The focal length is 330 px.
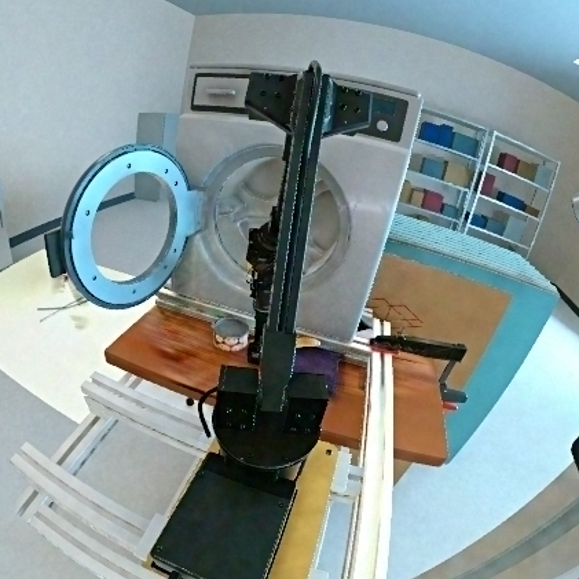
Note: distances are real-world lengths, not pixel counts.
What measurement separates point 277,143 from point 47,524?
62.5 cm

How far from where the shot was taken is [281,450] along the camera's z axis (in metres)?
0.248

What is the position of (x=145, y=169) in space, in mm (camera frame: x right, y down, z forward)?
(-201, -170, 407)

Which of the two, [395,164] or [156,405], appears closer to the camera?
[156,405]

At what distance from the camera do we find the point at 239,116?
0.481 meters

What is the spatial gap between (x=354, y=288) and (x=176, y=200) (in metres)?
0.326

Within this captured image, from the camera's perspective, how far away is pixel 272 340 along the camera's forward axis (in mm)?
240

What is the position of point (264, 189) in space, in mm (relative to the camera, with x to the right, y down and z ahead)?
(-50, -203, 638)

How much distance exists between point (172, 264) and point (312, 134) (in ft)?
1.271

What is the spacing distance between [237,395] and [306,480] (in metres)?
0.155

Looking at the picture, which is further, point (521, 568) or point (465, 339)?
point (465, 339)

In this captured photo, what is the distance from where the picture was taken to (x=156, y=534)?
23.0 cm

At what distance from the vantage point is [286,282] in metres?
0.238

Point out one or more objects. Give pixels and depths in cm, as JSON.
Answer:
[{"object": "washing machine door", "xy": [154, 220], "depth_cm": 47.0}, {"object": "washing machine soap drawer", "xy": [231, 94], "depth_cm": 45.4}]

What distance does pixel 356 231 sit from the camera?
500mm

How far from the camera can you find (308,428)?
26.2 cm

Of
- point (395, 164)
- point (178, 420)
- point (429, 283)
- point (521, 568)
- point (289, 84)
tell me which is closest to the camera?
point (521, 568)

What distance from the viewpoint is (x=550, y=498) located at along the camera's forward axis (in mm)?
71
